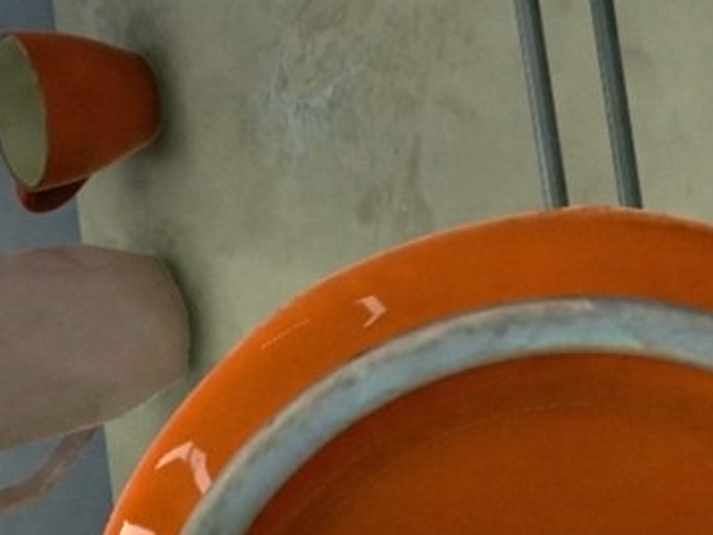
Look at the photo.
What distance separates the small red orange cup at x=70, y=103 from the camera in centimetres? 64.3
Of the spot at x=16, y=40 and the spot at x=548, y=340, which is a longer way from the camera? spot at x=16, y=40
How far is the spot at x=18, y=257 from where the picture was taken in centimetres? 66.9
Looking at this photo, would you say the spot at x=520, y=502 is nearer to the camera than the spot at x=64, y=176? yep
I want the depth gap: how far behind the spot at x=478, y=476 is the spot at x=447, y=89 in centimetres? 37.9
I'm wondering how far the small red orange cup at x=70, y=103 is from the spot at x=18, y=257. Give it in centimetres. 7.1
